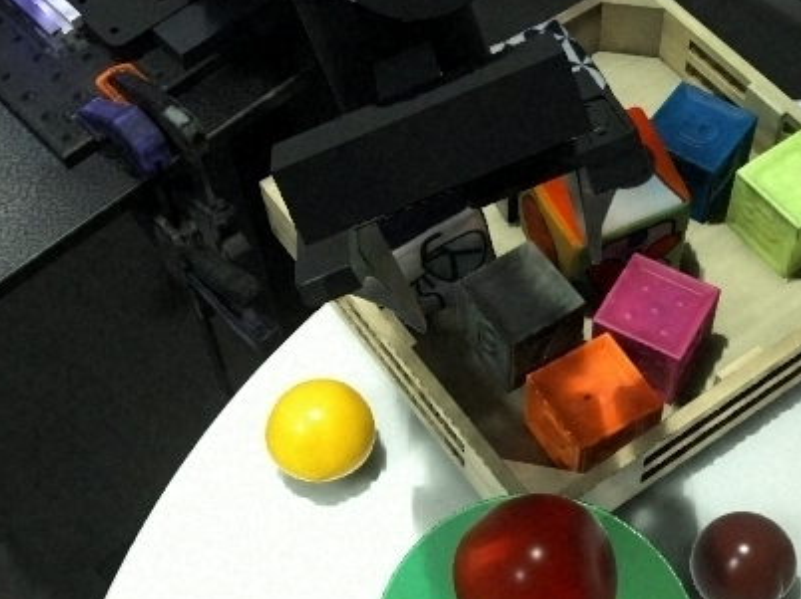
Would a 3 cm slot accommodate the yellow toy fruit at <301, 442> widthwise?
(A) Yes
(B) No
(B) No
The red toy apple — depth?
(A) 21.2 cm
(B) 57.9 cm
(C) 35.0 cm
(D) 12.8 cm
(B) 57.9 cm
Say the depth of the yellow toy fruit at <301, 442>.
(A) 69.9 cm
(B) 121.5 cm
(A) 69.9 cm
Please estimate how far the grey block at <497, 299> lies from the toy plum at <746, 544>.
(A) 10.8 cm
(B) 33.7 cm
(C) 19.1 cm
(C) 19.1 cm
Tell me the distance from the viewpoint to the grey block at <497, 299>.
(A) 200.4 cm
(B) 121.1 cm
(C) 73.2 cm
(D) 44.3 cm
(C) 73.2 cm
